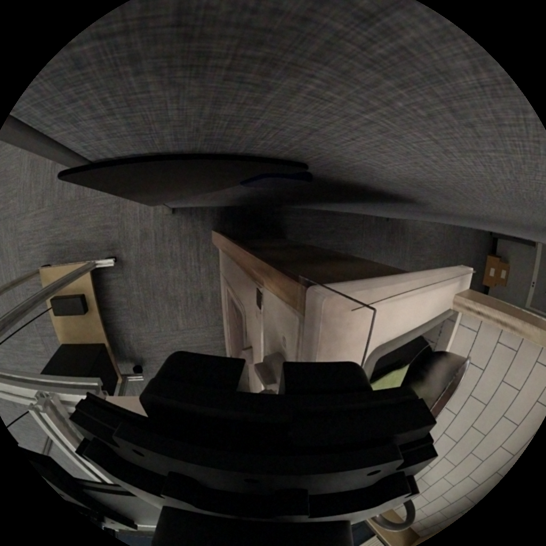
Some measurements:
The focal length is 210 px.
For the log: distance between point 177,254 and point 218,182?
(A) 54.0 centimeters
(B) 28.5 centimeters
(A) 54.0 centimeters
I'd like the distance from the camera to point 274,194.
(A) 55.9 centimeters
(B) 35.5 centimeters
(B) 35.5 centimeters
Is point 218,182 farther from the camera than point 95,366?
(A) Yes
(B) No
(B) No
Camera distance of point 173,254?
(A) 131.2 centimeters
(B) 65.1 centimeters
(B) 65.1 centimeters
Between point 250,84 and point 177,254, what's closest to the camera?
(A) point 177,254
(B) point 250,84
(B) point 250,84
Find the distance between point 338,181 and the camera.
(A) 12.7 centimeters
(B) 19.9 centimeters
(C) 31.0 centimeters
(D) 48.2 centimeters
(B) 19.9 centimeters
